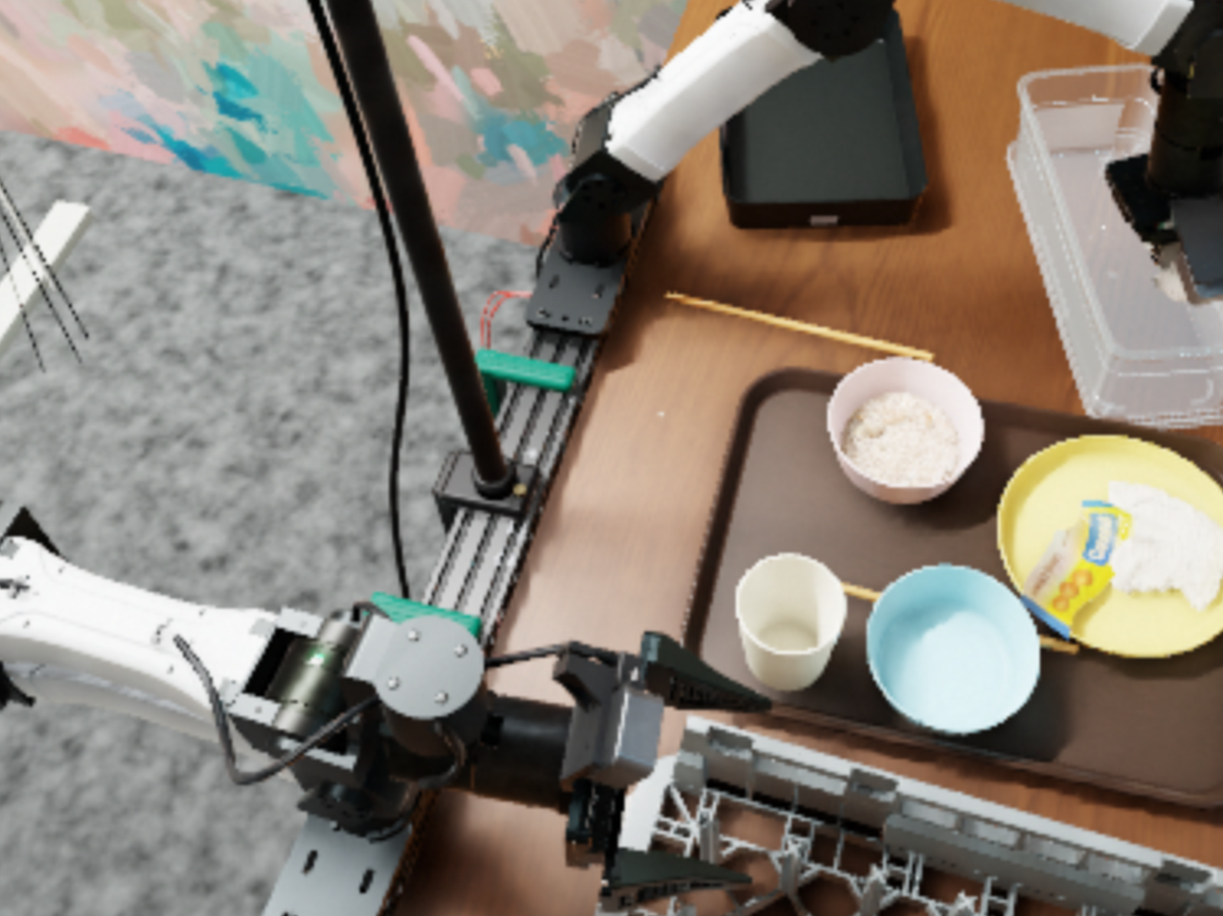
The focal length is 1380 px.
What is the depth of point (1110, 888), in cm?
85.7
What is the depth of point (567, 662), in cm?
70.1
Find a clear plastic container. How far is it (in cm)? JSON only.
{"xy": [1182, 420], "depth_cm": 111.3}
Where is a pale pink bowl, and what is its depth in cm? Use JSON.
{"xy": [851, 387], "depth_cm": 110.5}
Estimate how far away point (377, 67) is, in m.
0.73
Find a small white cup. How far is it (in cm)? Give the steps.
Pixel: (776, 642)
Edge pixels: (791, 553), (791, 690)
Apparent size = 690 − 553 = 137 px
Real size ≈ 9.6 cm
Distance = focal length × real size ÷ apparent size = 1380 × 9.6 ÷ 137 = 96.7 cm
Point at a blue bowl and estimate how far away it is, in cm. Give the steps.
Pixel: (982, 652)
Edge pixels: (866, 651), (1039, 651)
Apparent size = 1039 − 866 = 173 px
Real size ≈ 12.0 cm
Distance = focal length × real size ÷ apparent size = 1380 × 12.0 ÷ 173 = 95.7 cm
